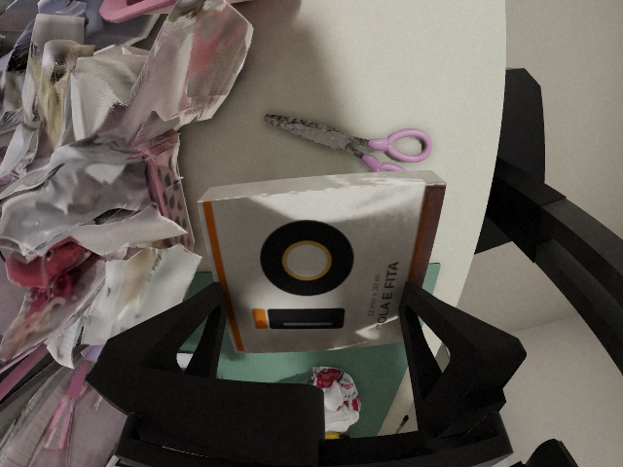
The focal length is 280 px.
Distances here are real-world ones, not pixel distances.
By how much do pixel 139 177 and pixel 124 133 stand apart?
0.04m

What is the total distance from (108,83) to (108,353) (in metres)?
0.13

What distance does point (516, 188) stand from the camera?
50.2cm

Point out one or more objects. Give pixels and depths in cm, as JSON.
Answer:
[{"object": "pink handled scissors", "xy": [386, 143], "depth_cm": 22.8}, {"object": "white product box", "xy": [324, 287], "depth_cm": 13.5}]

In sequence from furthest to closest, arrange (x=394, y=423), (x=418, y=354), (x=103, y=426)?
(x=394, y=423)
(x=103, y=426)
(x=418, y=354)

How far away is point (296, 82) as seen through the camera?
209 millimetres

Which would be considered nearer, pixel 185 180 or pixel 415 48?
pixel 415 48

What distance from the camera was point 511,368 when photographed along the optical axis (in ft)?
0.23

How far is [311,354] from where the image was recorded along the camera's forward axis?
14.61 inches

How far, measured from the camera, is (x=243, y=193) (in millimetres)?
116

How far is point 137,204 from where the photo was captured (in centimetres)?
17.9

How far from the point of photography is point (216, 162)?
0.24 meters

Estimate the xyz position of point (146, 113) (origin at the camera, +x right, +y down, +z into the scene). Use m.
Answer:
(-0.088, -0.064, 0.124)

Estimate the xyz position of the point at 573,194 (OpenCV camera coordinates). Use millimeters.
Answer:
(1368, -206, 1021)

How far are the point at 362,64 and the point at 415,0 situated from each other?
78mm

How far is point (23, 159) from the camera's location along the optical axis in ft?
0.58

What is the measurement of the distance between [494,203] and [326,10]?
67.1 centimetres

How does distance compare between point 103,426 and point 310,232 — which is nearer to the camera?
point 310,232
